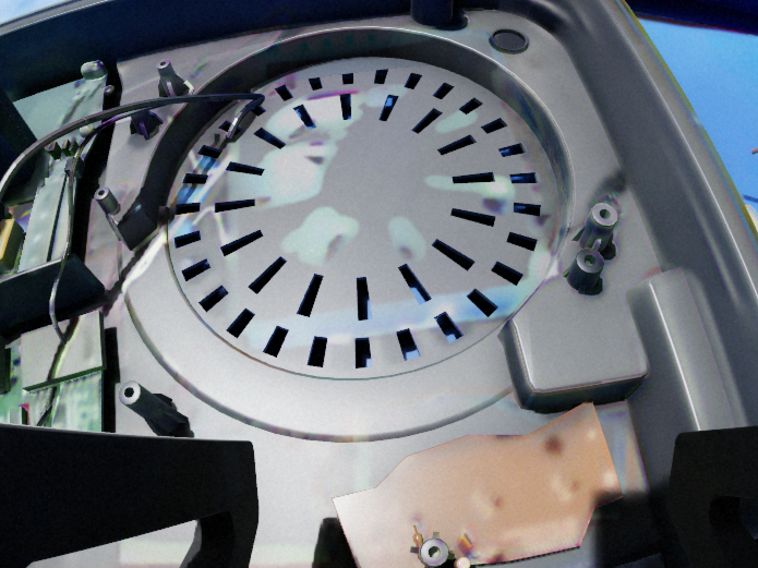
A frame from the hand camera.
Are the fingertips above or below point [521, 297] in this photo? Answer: The fingertips appear below point [521, 297] in the photo.
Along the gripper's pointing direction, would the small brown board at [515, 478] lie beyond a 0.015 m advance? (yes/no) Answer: Yes.
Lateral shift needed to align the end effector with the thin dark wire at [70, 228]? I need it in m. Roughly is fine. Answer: For the thin dark wire at [70, 228]: 0.09 m to the left.
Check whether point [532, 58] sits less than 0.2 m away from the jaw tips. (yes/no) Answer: Yes.
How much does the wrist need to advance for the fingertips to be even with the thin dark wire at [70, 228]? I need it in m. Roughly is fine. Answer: Looks like 0.04 m.
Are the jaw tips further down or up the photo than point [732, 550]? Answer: The jaw tips are further up in the photo.
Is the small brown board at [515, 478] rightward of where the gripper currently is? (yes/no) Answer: Yes.
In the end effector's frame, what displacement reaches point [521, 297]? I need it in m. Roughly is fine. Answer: The move is 0.02 m to the right, 0.02 m up and 0.06 m forward.
